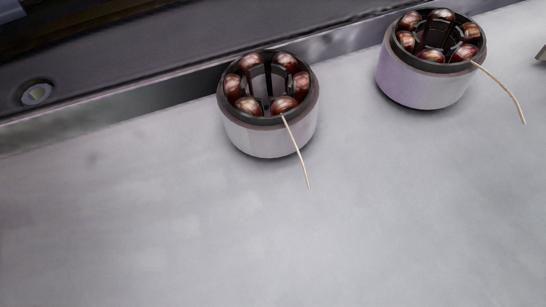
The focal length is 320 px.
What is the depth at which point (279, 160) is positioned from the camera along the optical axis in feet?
0.39

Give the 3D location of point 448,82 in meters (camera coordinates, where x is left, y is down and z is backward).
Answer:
(-0.061, -0.024, -0.111)

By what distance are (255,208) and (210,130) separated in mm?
39

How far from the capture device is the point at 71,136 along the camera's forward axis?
0.13 metres

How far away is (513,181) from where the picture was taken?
0.11 metres

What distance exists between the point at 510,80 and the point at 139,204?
0.508ft

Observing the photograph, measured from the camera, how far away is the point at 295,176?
116 millimetres

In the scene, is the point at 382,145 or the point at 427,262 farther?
the point at 382,145

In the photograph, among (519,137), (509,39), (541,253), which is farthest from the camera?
(509,39)

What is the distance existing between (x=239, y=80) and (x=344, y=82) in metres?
0.05

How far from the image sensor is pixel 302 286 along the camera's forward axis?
96mm

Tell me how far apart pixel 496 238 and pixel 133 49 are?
0.15 m

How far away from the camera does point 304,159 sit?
0.392 ft

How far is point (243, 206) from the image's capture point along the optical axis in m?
0.11

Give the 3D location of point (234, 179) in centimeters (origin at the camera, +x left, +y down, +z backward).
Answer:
(1.4, 0.9, -11.7)

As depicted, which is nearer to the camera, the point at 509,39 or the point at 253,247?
the point at 253,247

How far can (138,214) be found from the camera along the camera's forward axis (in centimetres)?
11.2
